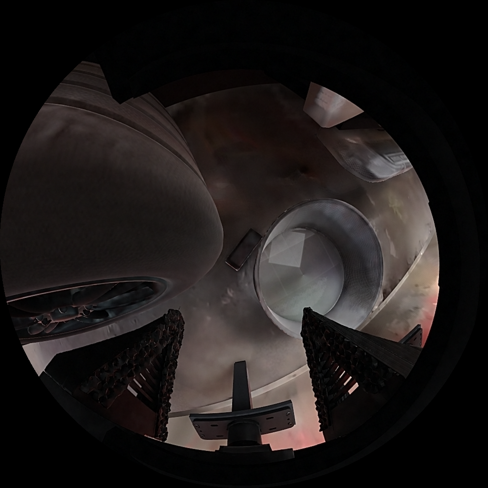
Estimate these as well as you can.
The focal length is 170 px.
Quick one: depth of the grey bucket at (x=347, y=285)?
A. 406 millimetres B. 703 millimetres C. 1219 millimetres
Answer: A
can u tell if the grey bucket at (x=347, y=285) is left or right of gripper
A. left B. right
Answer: B
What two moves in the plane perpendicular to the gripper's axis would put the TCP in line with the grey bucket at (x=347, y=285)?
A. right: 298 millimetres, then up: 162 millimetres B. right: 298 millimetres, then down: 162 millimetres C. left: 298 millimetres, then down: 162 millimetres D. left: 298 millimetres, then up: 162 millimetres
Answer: B
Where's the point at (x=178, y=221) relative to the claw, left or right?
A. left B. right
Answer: A
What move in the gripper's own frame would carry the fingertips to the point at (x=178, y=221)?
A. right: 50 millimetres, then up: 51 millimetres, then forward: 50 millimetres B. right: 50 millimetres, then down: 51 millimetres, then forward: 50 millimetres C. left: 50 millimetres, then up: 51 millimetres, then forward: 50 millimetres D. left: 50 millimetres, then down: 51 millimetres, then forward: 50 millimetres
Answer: C
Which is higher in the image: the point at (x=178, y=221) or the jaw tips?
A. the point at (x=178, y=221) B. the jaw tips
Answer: A
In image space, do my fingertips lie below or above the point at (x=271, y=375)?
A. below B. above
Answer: B
